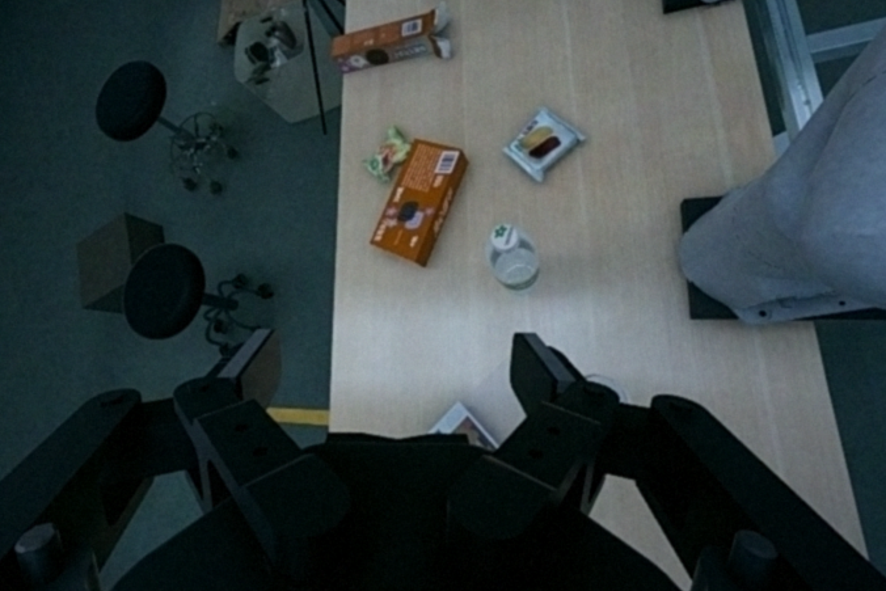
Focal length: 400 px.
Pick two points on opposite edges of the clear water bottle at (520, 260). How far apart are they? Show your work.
True span ≈ 6.0 cm
Edges: (491, 270), (538, 254)
Span in the image = sqrt((538 - 491)^2 + (270 - 254)^2) = 50 px
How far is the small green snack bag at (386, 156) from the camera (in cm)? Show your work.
True span ≈ 9.2 cm
Edges: (373, 173), (403, 137)
Span in the image = sqrt((403 - 373)^2 + (173 - 137)^2) = 47 px
Distance from the camera = focal length * true span / span in the image = 400 * 9.2 / 47 = 78.3 cm
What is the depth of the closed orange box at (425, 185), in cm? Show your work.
True span ≈ 21.0 cm
Edges: (396, 256), (443, 145)
Span in the image = sqrt((443 - 396)^2 + (256 - 145)^2) = 121 px
Distance from the camera = focal length * true span / span in the image = 400 * 21.0 / 121 = 69.4 cm
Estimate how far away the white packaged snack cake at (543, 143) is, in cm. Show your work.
True span ≈ 9.4 cm
Edges: (523, 167), (563, 121)
Span in the image = sqrt((563 - 523)^2 + (167 - 121)^2) = 61 px
Distance from the camera = focal length * true span / span in the image = 400 * 9.4 / 61 = 61.6 cm
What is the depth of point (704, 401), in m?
0.539
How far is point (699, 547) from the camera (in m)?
0.079
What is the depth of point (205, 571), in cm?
5.8
